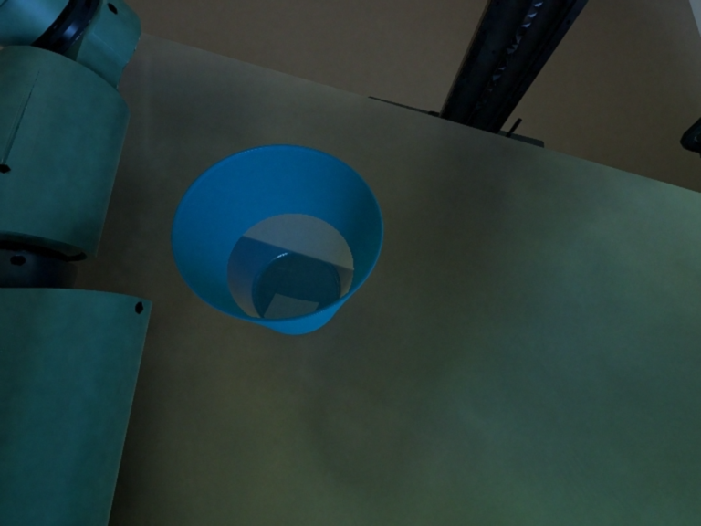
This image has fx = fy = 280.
The depth at the blue plastic cup located at (270, 247) is 14.8 cm.
The spot at (53, 468) appears at a camera distance of 8.6 cm.
From where the picture was taken, the spot at (63, 24) is about 12.6 cm away.
The spot at (65, 135) and the spot at (14, 390) differ in depth, and the closer of them is the spot at (14, 390).
Relative to the camera, the spot at (98, 428) sits at a depth of 9.7 cm.
The blue plastic cup located at (270, 247) and the spot at (63, 24) sit about 13.3 cm from each other.
The depth of the spot at (48, 380) is 8.9 cm.
The distance of the spot at (65, 135) from the spot at (98, 428) is about 11.6 cm.
